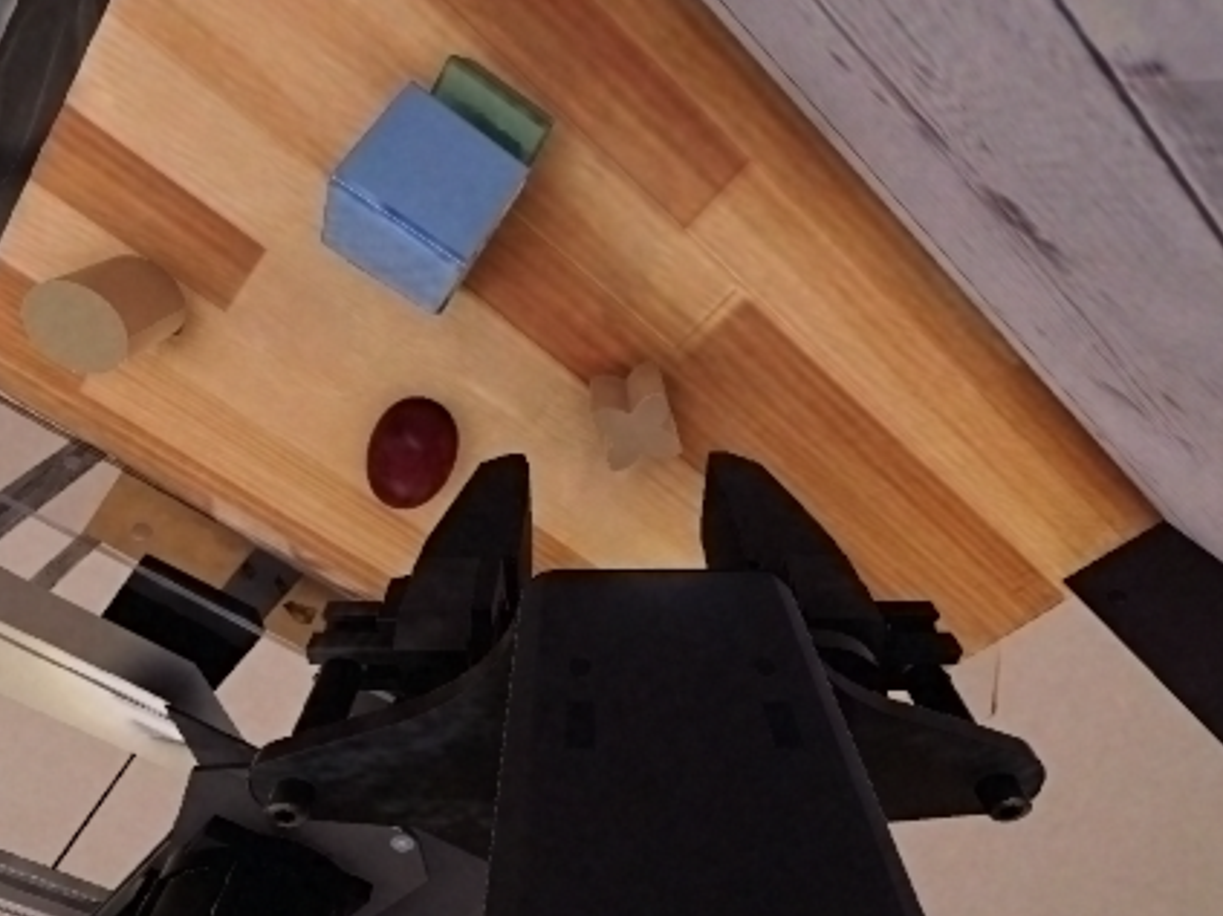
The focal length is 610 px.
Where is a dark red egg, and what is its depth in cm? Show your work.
Position in the image: (420, 469)
Edge pixels: (367, 452), (456, 452)
Size in the image = 456 - 367 = 89 px
True size ≈ 3.1 cm
Distance = focal length · true size / size in the image = 610 · 3.1 / 89 = 21.2 cm
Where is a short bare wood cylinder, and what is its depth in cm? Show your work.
Position in the image: (105, 336)
Edge pixels: (88, 266), (122, 363)
Size in the image = √((122 - 88)² + (363 - 266)²) = 103 px
True size ≈ 3.0 cm
Distance = focal length · true size / size in the image = 610 · 3.0 / 103 = 17.8 cm
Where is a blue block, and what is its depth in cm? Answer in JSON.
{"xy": [440, 212], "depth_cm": 11.8}
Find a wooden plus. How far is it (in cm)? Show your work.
Position in the image: (634, 403)
Edge pixels: (595, 427), (667, 406)
Size in the image = √((667 - 595)² + (427 - 406)²) = 75 px
True size ≈ 2.3 cm
Distance = focal length · true size / size in the image = 610 · 2.3 / 75 = 18.7 cm
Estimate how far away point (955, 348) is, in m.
0.211
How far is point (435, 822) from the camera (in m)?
0.082
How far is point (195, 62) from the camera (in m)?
0.173
